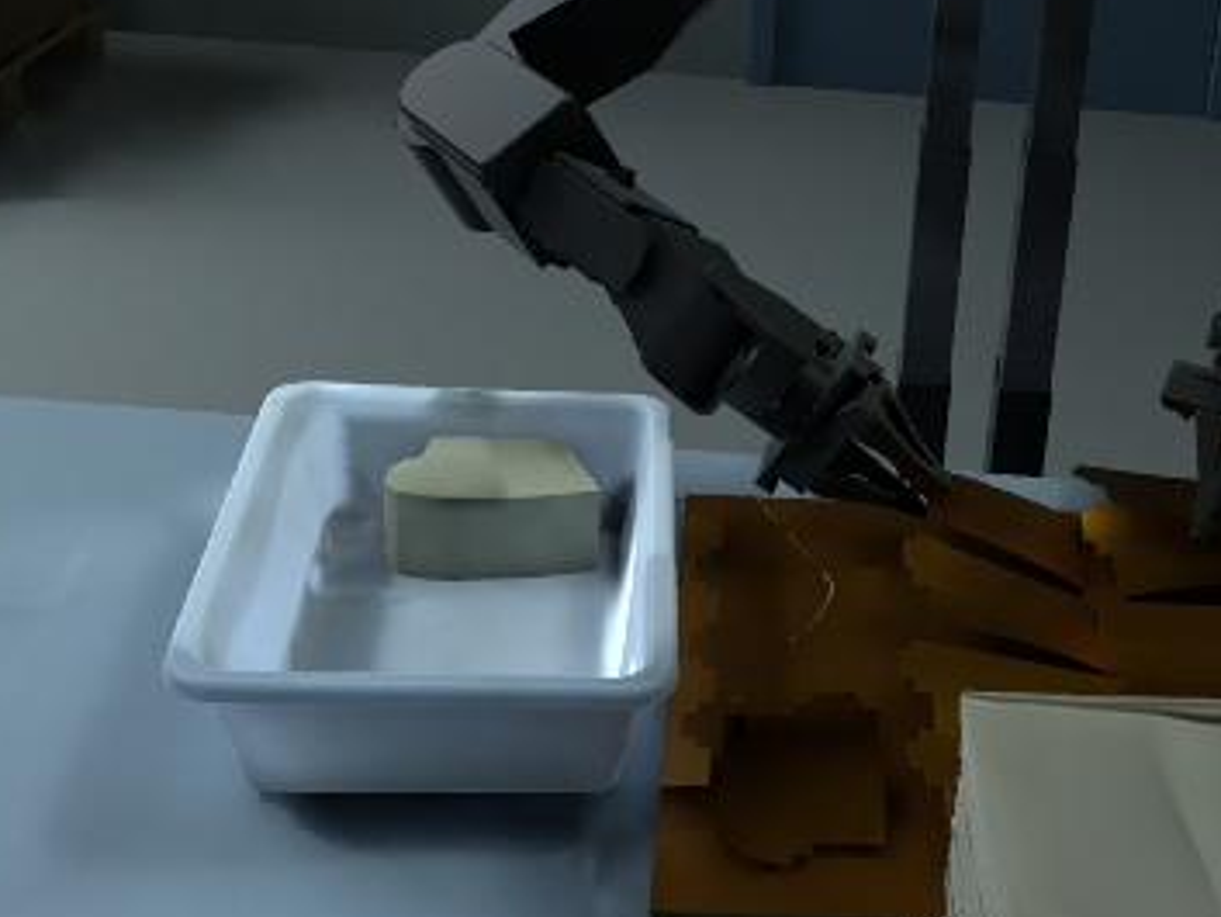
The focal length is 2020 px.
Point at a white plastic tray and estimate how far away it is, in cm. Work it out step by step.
Pixel: (261, 634)
Edges: (190, 586), (673, 586)
Size in the image = 673 − 190 = 483 px
True size ≈ 24.5 cm
Depth = focal length × true size ÷ size in the image = 2020 × 24.5 ÷ 483 = 102.5 cm
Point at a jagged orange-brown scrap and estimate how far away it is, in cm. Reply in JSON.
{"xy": [676, 766], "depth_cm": 103.6}
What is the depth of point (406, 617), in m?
1.166
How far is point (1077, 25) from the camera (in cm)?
173.0
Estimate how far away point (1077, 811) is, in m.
0.814
